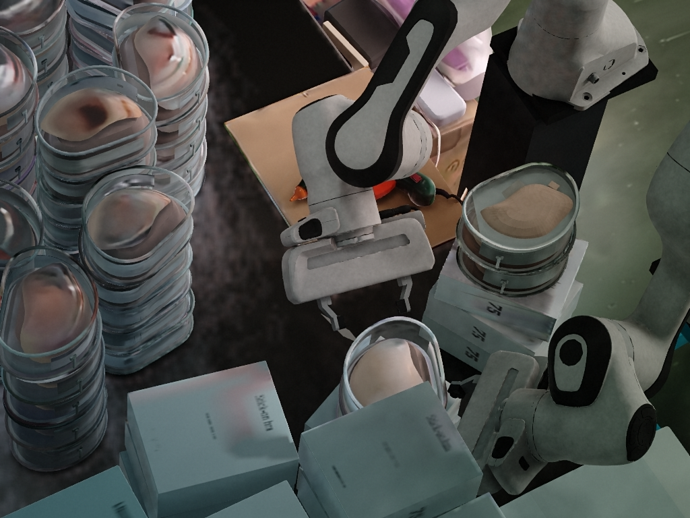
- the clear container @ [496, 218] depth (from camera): 9.8 feet
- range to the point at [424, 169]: 11.2 feet
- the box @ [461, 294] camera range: 10.2 feet
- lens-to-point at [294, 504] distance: 8.5 feet
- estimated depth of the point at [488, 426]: 9.2 feet
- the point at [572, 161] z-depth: 12.0 feet
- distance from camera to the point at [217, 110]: 11.3 feet
